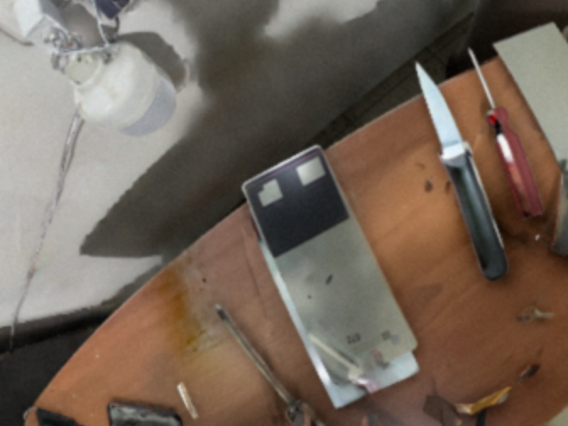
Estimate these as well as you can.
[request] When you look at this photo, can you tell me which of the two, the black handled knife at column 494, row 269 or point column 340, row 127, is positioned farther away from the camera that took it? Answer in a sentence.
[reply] Between the black handled knife at column 494, row 269 and point column 340, row 127, the object deeper in the scene is point column 340, row 127.
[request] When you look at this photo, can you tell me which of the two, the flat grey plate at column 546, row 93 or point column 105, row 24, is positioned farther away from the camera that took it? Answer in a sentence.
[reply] Between the flat grey plate at column 546, row 93 and point column 105, row 24, the object deeper in the scene is point column 105, row 24.
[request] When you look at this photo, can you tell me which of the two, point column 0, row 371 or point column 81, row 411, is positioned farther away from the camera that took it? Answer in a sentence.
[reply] Between point column 0, row 371 and point column 81, row 411, the object deeper in the scene is point column 0, row 371.
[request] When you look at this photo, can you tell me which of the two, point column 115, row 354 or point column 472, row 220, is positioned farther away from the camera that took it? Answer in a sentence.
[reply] Between point column 115, row 354 and point column 472, row 220, the object deeper in the scene is point column 115, row 354.
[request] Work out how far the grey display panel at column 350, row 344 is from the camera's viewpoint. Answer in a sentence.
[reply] From the lens, the grey display panel at column 350, row 344 is about 254 millimetres away.
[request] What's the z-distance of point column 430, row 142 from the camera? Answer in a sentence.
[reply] From where the picture was taken, point column 430, row 142 is about 261 millimetres away.
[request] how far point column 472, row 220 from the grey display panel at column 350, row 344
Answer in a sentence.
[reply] A string stretched from point column 472, row 220 to the grey display panel at column 350, row 344 would measure 119 millimetres.
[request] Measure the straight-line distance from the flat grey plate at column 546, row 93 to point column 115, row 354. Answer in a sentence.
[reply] The estimated distance from point column 115, row 354 to the flat grey plate at column 546, row 93 is 402 millimetres.
